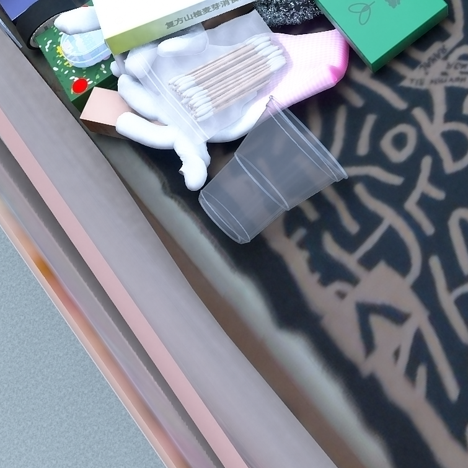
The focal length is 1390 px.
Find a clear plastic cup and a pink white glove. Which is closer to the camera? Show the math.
Clear plastic cup: at (262, 173), depth: about 78.4 cm
Pink white glove: at (87, 21), depth: about 87.2 cm
Depths: 78.4 < 87.2
Closer to the camera: clear plastic cup
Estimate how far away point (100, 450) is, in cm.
164.2
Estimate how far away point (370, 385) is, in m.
0.762
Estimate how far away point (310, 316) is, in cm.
79.2
